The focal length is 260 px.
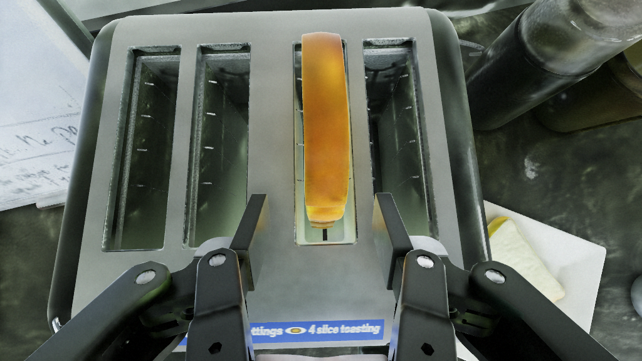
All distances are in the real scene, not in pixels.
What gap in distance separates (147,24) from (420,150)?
213mm

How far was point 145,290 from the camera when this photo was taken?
0.070 metres

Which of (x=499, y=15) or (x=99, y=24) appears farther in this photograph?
(x=499, y=15)

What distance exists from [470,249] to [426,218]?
35mm

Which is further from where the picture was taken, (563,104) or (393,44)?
(563,104)

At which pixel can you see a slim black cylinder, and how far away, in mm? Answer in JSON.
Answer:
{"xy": [515, 87], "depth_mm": 268}

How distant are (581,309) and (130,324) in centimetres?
44.0

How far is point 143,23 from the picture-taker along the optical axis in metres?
0.185

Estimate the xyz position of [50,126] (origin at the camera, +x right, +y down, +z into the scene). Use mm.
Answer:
(-277, -55, 265)

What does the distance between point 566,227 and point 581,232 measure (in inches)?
0.76

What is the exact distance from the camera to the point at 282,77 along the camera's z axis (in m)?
0.173

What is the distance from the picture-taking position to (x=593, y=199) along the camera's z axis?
34.3 cm

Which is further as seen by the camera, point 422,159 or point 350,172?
point 350,172

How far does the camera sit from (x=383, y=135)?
11.59 inches

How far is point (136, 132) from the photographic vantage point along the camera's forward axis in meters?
0.191

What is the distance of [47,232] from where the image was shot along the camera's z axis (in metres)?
0.339

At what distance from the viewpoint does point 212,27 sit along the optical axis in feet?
0.597

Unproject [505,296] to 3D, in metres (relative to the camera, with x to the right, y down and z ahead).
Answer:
(0.049, 0.031, 0.069)

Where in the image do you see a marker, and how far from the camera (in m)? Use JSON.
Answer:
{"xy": [45, 203], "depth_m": 0.333}
